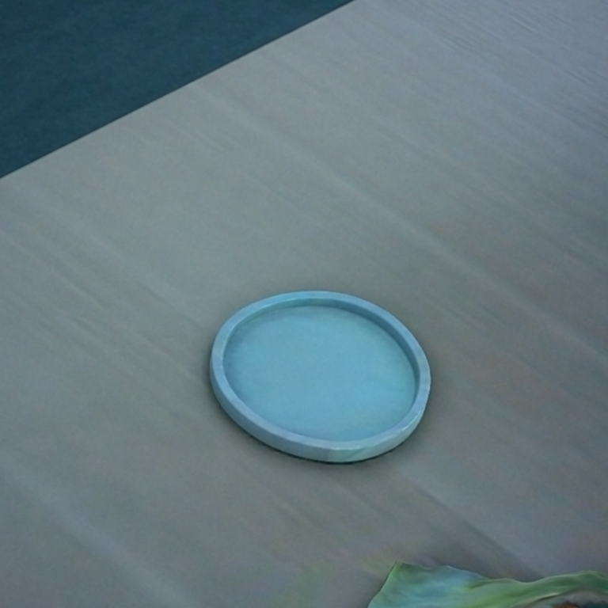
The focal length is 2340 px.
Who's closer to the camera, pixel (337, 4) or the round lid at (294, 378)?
the round lid at (294, 378)
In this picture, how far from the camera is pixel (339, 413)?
approx. 723mm
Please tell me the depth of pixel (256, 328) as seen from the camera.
approx. 748mm
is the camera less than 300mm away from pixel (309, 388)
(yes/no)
no
